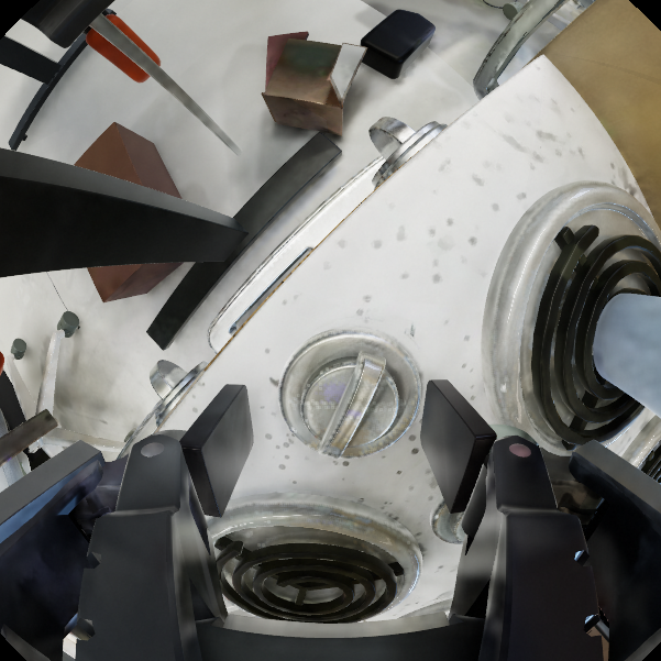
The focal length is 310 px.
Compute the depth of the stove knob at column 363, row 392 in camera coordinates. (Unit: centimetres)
9.3

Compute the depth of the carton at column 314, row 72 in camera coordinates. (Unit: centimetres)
43.5

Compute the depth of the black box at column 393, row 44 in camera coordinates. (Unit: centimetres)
45.1

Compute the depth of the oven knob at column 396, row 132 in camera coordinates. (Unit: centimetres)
12.1

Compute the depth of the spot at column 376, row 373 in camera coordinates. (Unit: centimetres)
9.4

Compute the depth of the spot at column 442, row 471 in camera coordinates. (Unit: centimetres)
7.1

